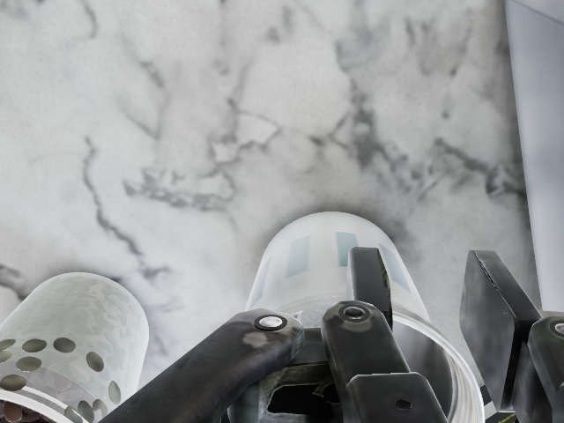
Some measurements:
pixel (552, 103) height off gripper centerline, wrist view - Up: 2.9 cm
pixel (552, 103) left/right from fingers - Right: 5.7 cm
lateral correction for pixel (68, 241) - Left
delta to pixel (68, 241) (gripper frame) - Left: 14.4 cm, down: 5.6 cm, forward: 15.9 cm
